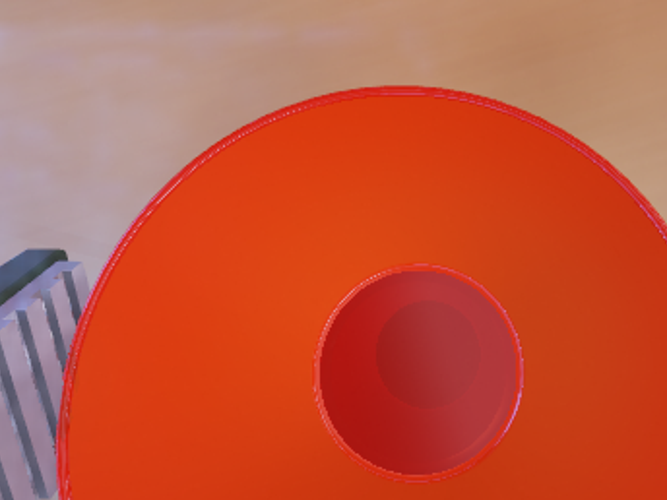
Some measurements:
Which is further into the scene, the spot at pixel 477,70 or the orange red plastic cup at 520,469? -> the spot at pixel 477,70
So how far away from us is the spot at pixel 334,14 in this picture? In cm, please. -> 33.3 centimetres
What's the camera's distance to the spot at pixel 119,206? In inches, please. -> 13.3 inches
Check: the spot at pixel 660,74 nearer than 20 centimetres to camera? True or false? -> false
